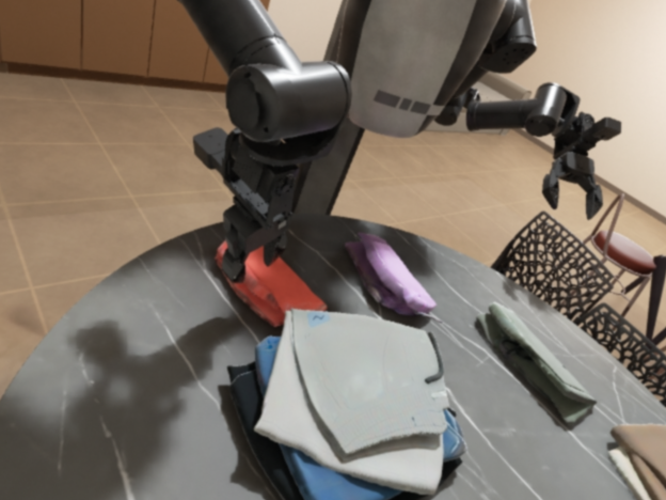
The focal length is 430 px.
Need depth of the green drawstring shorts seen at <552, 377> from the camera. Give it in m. approx. 0.828 m
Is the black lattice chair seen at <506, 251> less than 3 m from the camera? yes
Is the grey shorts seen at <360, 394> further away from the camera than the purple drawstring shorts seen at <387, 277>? no
